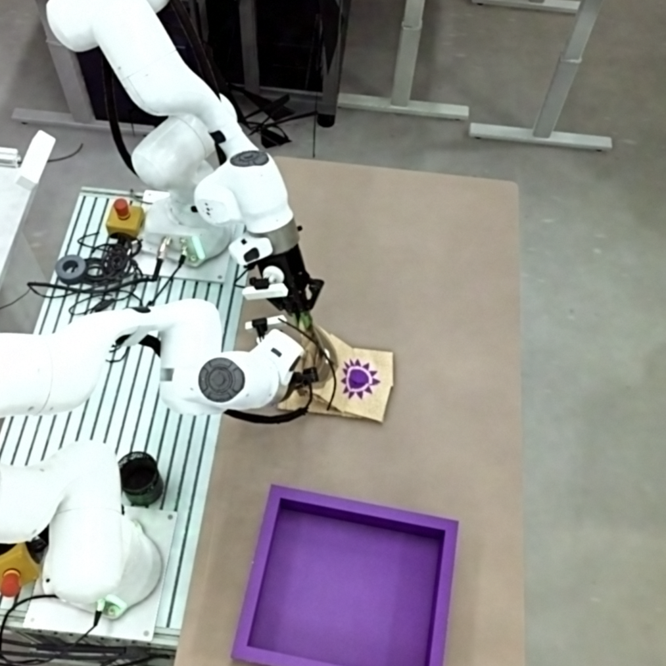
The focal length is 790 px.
Is the pen cup seen at <142, 480> less than 3 meters from the camera? Answer in JSON. -> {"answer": true}
Is the tub seen at <317, 620> in excess of 3 meters from the lens? Answer in JSON. -> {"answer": false}
At what distance from the camera does the spot at pixel <91, 428> appear (m)? Answer in JSON. -> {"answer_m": 1.70}
